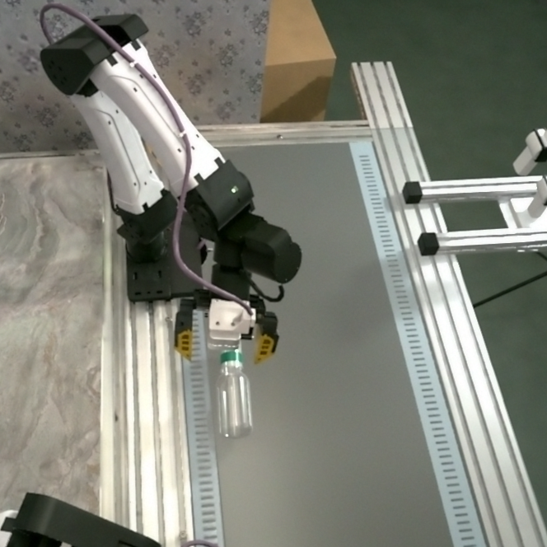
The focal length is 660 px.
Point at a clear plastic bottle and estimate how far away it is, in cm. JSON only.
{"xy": [236, 408], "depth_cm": 95.6}
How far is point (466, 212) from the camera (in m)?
2.259
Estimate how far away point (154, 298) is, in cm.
107.8
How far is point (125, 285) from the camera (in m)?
1.117
